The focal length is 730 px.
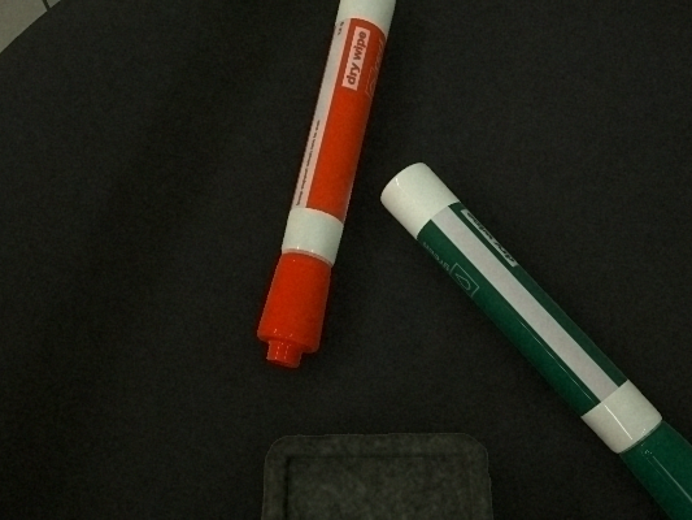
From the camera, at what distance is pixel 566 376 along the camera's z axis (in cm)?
18.1

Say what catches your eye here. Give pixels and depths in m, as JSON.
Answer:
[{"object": "green marker", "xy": [555, 352], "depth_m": 0.182}, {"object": "red marker", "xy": [360, 33], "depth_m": 0.218}]

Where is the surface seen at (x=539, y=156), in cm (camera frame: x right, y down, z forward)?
(5.9, -3.1, 22.0)

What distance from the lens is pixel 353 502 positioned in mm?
155

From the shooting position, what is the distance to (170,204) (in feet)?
0.74

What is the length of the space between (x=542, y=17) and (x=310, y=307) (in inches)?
4.92

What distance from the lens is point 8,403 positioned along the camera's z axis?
204 millimetres

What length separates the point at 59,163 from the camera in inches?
9.32

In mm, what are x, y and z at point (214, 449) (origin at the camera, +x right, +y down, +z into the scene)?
(-35, 50, 192)

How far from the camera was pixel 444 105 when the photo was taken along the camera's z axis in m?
0.23

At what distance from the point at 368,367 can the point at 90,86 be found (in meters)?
0.14

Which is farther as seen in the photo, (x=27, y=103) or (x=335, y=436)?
(x=27, y=103)

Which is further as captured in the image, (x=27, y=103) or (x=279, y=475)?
(x=27, y=103)

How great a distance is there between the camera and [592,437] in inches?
7.44

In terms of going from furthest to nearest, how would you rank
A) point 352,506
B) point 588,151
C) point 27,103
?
1. point 27,103
2. point 588,151
3. point 352,506

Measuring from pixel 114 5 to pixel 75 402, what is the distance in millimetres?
140

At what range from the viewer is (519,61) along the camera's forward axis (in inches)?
9.10

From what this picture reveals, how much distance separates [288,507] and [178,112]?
5.38 inches
